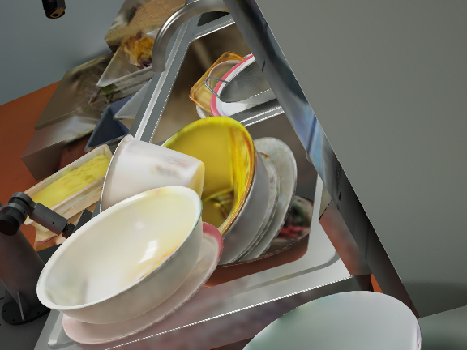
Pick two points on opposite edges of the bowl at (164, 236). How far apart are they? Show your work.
Real size ≈ 26.9 cm
Edges: (53, 309), (201, 210)
Size in pixels = √((201 - 53)² + (309 - 210)²) = 178 px
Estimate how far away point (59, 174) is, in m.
4.063
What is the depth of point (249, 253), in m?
1.859
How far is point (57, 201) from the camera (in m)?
3.881
